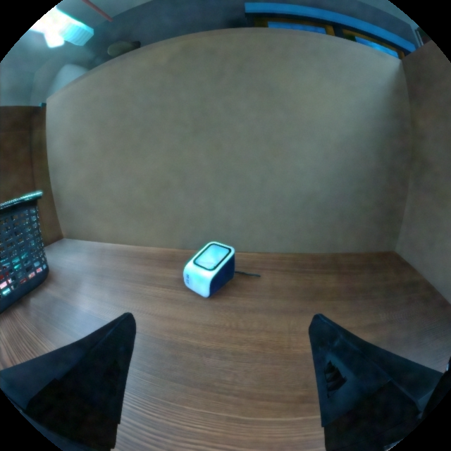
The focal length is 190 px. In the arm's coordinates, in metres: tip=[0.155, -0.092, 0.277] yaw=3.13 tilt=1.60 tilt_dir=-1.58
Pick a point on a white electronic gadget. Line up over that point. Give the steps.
White electronic gadget: at (218, 267)
Going straight down, the gripper lands at: (229, 420)
Gap right in the picture: about -0.021 m
Gap up in the picture: about 0.303 m
Picture right, in the arm's axes = (cos(yaw), sin(yaw)) = (cos(3.13), sin(3.13)) = (-1.000, 0.012)
Picture up, in the arm's axes = (-sin(yaw), cos(yaw)) = (-0.012, -1.000)
Move = gap right * picture right + gap up * picture up = -0.021 * (-1.000, 0.012) + 0.303 * (-0.012, -1.000) = (0.017, -0.303) m
Goal = tip + move = (0.155, -0.092) + (0.017, -0.303) = (0.172, -0.395) m
Length of the move = sqrt(0.017^2 + (-0.303)^2) = 0.303 m
Lined up to begin with (within 0.02 m)? 0.303 >= 0.02, so no
